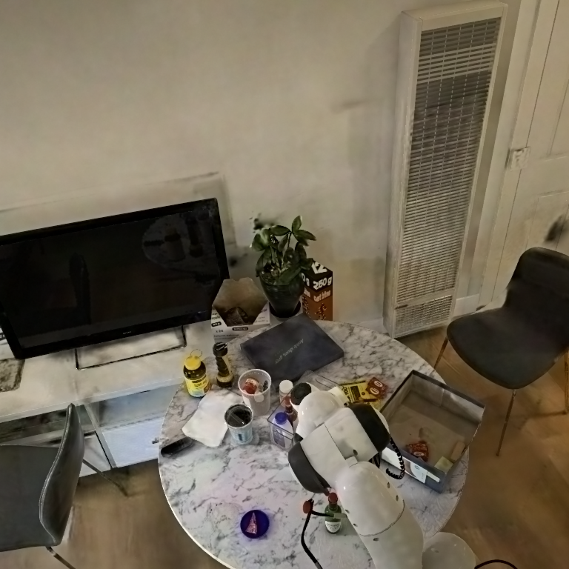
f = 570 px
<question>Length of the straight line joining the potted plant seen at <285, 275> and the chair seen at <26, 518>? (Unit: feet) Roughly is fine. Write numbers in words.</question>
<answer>four feet</answer>
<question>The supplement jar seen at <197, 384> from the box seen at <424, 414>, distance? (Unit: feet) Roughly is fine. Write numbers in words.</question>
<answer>three feet</answer>
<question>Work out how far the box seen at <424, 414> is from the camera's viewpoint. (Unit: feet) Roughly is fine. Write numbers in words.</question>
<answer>seven feet</answer>
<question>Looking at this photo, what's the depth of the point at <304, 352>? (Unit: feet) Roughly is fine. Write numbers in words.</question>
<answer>seven feet</answer>
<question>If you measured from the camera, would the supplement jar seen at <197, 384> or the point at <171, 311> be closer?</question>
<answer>the supplement jar seen at <197, 384></answer>
